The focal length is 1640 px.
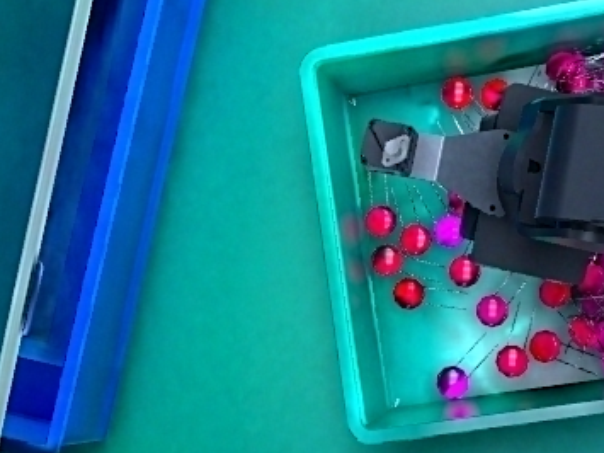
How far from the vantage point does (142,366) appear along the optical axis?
1046 millimetres

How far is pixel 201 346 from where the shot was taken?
1.04m

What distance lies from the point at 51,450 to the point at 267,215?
21.7 cm

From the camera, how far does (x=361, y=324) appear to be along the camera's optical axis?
38.84 inches

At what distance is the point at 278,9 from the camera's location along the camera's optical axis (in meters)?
1.06

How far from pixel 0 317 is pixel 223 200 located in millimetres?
322

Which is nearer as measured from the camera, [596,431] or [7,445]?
[7,445]

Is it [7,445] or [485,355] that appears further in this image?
[485,355]

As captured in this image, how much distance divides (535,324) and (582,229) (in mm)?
202

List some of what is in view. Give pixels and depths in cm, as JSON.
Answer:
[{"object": "green tray", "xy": [381, 394], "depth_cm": 100.1}, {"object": "blue bin", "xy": [96, 358], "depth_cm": 98.2}]

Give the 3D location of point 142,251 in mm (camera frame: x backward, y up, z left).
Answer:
(-1035, -16, 101)

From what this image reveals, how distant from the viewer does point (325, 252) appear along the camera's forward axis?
3.180 ft

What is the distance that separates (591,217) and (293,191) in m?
0.29

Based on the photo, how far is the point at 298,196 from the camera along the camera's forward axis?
3.413 ft

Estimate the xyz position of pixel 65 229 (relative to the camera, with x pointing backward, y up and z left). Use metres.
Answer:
(-0.976, -0.001, 0.142)

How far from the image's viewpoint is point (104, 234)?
0.93 meters

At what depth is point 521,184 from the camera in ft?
2.79
